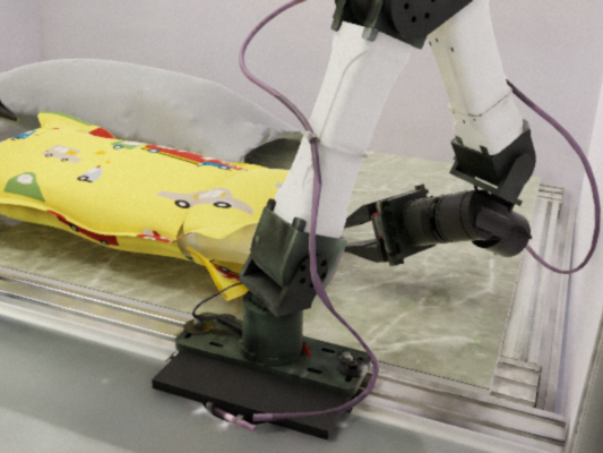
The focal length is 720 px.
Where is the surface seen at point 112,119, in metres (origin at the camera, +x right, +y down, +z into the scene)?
(-0.328, -0.186, 1.245)

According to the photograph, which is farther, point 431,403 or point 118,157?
point 118,157

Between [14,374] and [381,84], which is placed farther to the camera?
[14,374]

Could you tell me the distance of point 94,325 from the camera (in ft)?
2.681

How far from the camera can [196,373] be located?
0.721 meters

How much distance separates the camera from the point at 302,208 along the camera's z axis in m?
0.675

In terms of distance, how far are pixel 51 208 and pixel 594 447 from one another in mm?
758

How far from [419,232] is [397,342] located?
0.135 m

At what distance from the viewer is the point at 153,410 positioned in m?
0.682

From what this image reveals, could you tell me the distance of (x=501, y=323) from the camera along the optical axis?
2.827ft

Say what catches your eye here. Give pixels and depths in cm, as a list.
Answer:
- yellow pillow (22, 176): 96.1 cm

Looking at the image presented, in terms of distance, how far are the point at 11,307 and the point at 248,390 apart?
0.326 meters

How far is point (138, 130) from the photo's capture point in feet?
4.020

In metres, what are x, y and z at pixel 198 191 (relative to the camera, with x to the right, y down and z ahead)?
(-0.132, -0.044, 0.923)

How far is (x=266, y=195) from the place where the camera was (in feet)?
2.993

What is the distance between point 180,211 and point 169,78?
18.85 inches

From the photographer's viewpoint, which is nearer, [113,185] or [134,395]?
[134,395]

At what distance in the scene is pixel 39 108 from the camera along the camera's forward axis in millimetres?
1291
